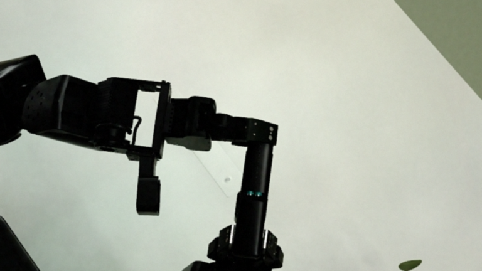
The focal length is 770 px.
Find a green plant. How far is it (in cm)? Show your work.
Pixel: (413, 265)
Opposite edges: (399, 268), (421, 262)
Span in pixels = √((421 - 399)² + (268 - 262)²) = 23 px
True span ≈ 4.5 cm
Depth = focal length × true span / span in pixels = 770 × 4.5 / 23 = 150.7 cm
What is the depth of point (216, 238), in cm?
103.5
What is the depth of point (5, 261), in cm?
85.7
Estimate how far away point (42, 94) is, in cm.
105.3
